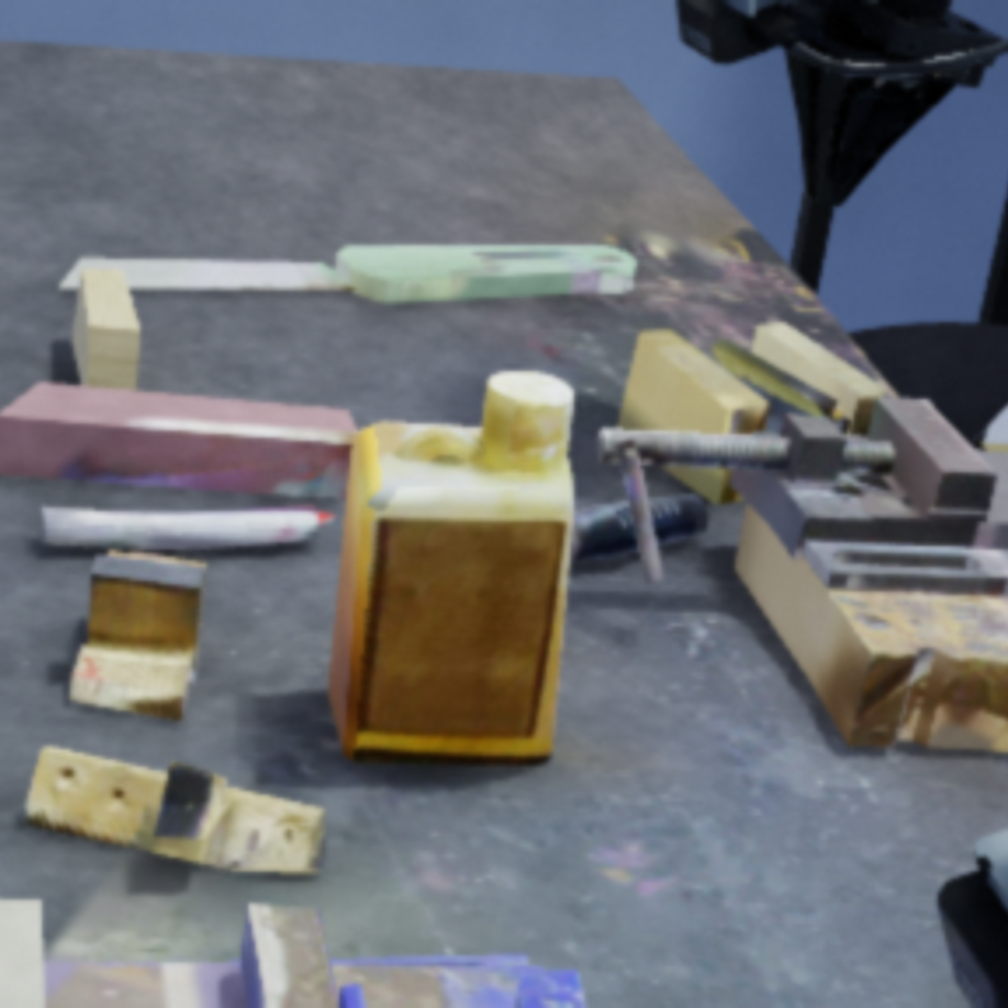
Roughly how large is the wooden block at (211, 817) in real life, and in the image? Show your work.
True span: about 10.5 cm
Edge pixels: (32, 778), (324, 842)
Span in pixels = sqrt((324 - 32)^2 + (842 - 778)^2) = 299 px
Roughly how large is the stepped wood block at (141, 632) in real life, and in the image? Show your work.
True span: about 6.2 cm
Edge pixels: (128, 709), (156, 553)
Span in pixels = sqrt((156 - 128)^2 + (709 - 553)^2) = 158 px
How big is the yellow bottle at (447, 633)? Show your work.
True span: about 13.0 cm
Edge pixels: (436, 762), (465, 427)
Span in pixels = sqrt((465 - 436)^2 + (762 - 427)^2) = 336 px
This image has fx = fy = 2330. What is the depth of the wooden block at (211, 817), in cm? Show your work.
Distance from the camera = focal length * true span / span in pixels = 2330 * 10.5 / 299 = 81.8 cm
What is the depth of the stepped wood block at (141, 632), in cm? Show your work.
Distance from the camera = focal length * true span / span in pixels = 2330 * 6.2 / 158 = 91.4 cm
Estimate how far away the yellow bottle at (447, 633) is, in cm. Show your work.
Distance from the camera = focal length * true span / span in pixels = 2330 * 13.0 / 336 = 90.1 cm
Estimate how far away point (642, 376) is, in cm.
116.8
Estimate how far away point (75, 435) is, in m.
1.066
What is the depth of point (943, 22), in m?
1.060
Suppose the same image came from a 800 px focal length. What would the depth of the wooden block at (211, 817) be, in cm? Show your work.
Distance from the camera = focal length * true span / span in pixels = 800 * 10.5 / 299 = 28.1 cm
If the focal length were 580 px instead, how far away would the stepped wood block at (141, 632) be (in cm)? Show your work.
Distance from the camera = focal length * true span / span in pixels = 580 * 6.2 / 158 = 22.8 cm
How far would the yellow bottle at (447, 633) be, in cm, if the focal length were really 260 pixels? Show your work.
Distance from the camera = focal length * true span / span in pixels = 260 * 13.0 / 336 = 10.1 cm
